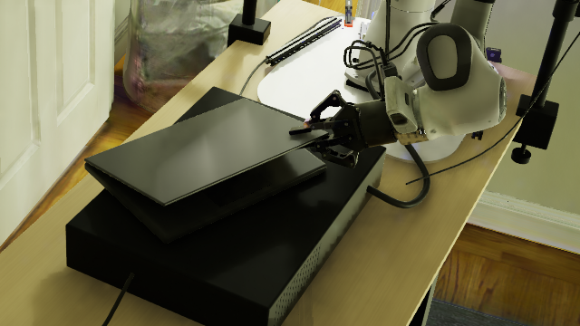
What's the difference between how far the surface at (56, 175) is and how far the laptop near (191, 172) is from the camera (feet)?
My estimate is 5.1 feet.

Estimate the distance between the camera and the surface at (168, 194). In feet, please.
Close to 5.4 feet.

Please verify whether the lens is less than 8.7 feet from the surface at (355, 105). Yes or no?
yes

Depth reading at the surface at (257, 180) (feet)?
The camera is 5.9 feet from the surface at (257, 180).

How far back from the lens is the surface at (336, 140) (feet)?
Estimated at 5.9 feet.

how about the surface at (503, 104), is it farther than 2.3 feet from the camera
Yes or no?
yes

